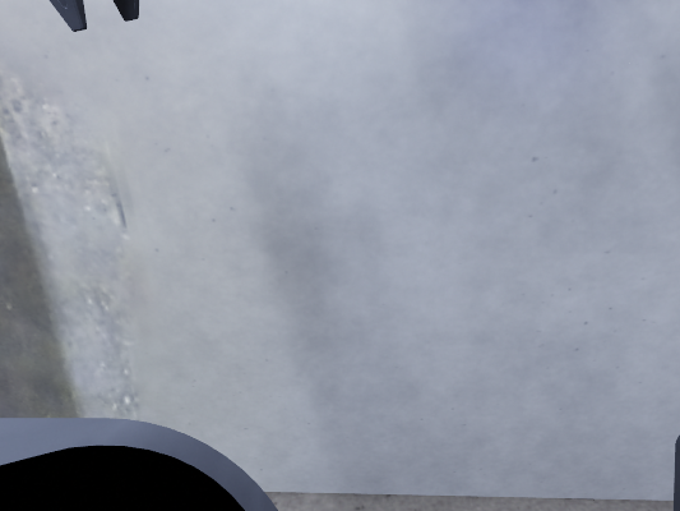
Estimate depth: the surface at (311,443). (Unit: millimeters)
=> roughly 1128 mm
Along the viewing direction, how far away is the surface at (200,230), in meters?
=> roughly 0.903 m
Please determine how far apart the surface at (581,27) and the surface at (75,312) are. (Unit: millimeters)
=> roughly 842 mm
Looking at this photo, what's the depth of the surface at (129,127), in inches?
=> roughly 32.5 in
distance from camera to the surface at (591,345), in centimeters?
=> roughly 97.9 cm
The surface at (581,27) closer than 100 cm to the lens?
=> yes
